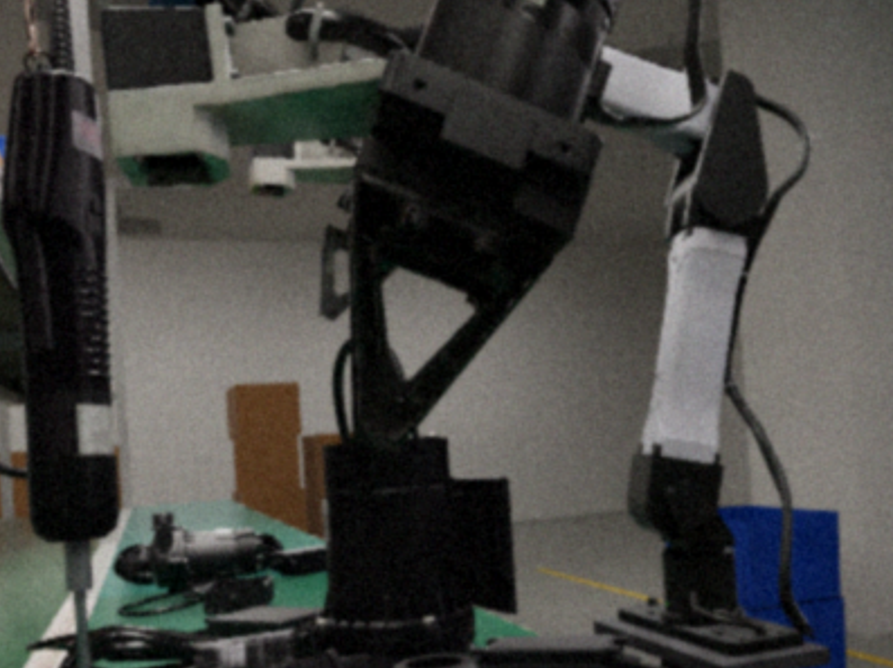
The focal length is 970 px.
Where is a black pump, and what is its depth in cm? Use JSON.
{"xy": [214, 554], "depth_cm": 128.0}
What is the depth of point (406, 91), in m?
0.262
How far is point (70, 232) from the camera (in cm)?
41.2
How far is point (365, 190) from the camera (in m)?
0.284
